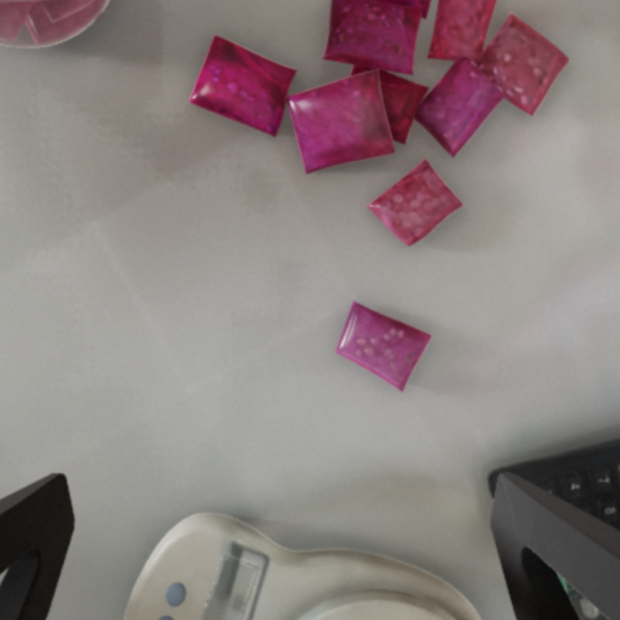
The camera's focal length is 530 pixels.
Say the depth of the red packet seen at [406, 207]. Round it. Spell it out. Thirty-two centimetres.
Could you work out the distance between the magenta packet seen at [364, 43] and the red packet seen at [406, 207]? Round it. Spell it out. Nine centimetres.
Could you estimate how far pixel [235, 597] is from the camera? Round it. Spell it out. Thirty-one centimetres.
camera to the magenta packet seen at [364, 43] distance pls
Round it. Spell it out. Thirty centimetres.
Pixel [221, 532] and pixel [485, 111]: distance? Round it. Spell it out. Twenty-nine centimetres.
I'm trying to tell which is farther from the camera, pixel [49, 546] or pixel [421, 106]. Pixel [421, 106].
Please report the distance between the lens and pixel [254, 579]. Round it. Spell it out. Thirty-one centimetres.
